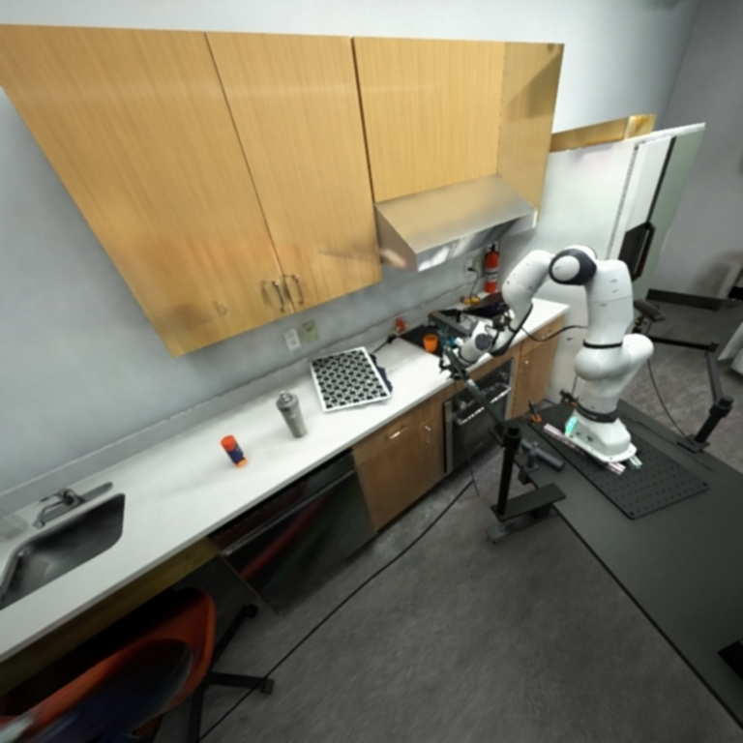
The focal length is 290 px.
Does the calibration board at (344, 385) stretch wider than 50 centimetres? No
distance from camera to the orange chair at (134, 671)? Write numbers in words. Seventy-six centimetres
